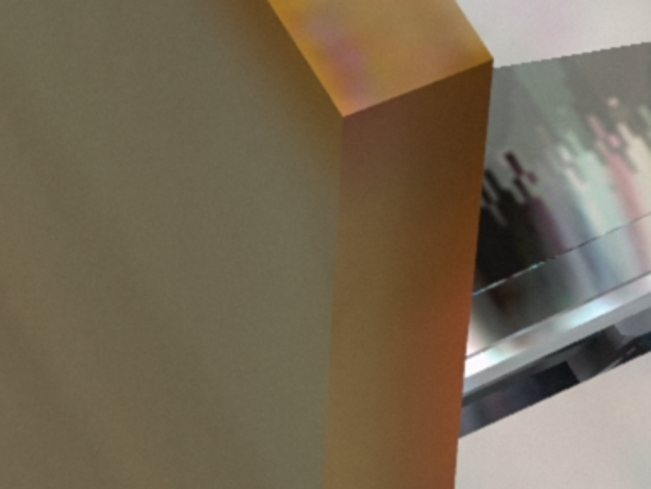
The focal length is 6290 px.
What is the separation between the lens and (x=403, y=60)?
0.954 feet

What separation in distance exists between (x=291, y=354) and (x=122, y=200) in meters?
0.021

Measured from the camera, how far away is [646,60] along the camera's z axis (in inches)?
21.11

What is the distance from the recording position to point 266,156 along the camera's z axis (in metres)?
0.302

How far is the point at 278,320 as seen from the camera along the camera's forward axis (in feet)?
1.021

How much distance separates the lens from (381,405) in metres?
0.312

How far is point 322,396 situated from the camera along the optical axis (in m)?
0.309

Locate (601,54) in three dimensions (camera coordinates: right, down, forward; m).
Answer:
(0.024, -0.016, 0.536)

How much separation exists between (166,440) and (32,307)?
0.060 feet

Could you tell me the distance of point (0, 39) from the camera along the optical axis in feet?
1.109

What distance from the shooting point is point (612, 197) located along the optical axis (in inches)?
20.83

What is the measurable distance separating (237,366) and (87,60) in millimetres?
18

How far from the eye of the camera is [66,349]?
0.351m

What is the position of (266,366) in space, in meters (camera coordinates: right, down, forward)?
(-0.003, 0.006, 0.316)

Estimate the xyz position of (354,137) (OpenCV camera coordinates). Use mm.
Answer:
(1, -5, 291)

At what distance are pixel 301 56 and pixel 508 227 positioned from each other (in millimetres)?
237
